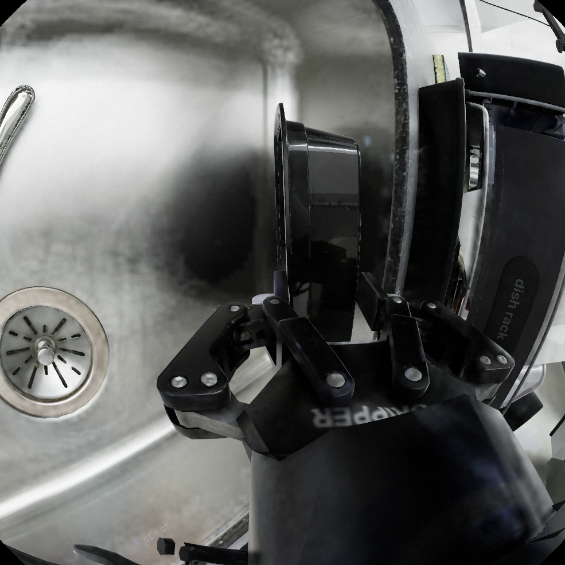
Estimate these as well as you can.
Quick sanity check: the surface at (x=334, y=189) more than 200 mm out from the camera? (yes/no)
No.
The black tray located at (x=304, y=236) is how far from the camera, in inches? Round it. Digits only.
6
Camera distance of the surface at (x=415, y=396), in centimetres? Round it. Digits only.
7
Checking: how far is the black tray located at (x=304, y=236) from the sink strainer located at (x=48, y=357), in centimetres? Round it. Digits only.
21
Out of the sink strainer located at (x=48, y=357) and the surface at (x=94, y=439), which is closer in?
sink strainer located at (x=48, y=357)
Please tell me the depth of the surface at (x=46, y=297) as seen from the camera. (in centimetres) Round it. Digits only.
13
